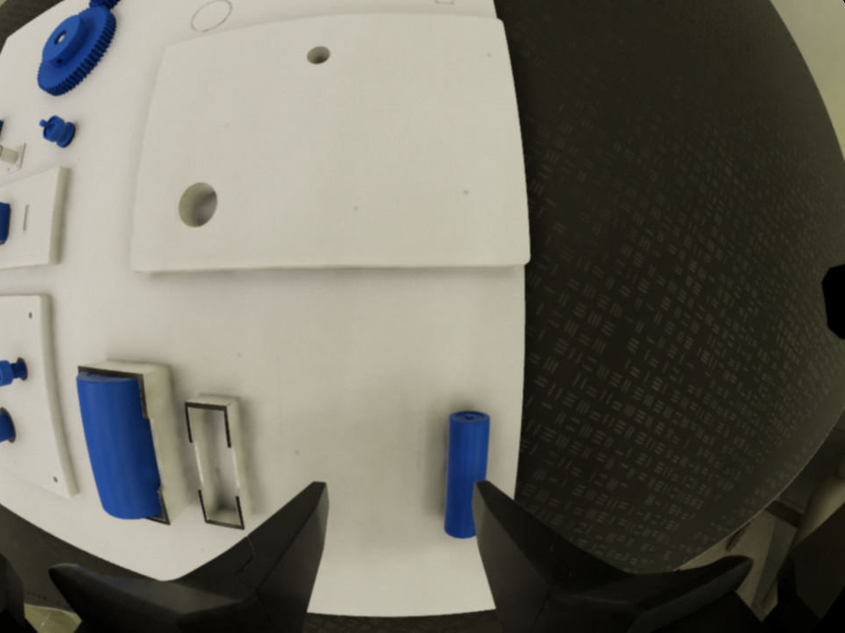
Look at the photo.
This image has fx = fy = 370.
Sideways adjustment for the blue thin rod? right: 21 mm
Need the left-right offset of the small blue fastener at [7, 371] wrt the fingertips. left: 195 mm
if the hand moves 100 mm straight ahead, does it still fall short of the large blue gear at [85, 50] no
Compared with the jaws, is the large blue gear at [85, 50] on the left or the right? left
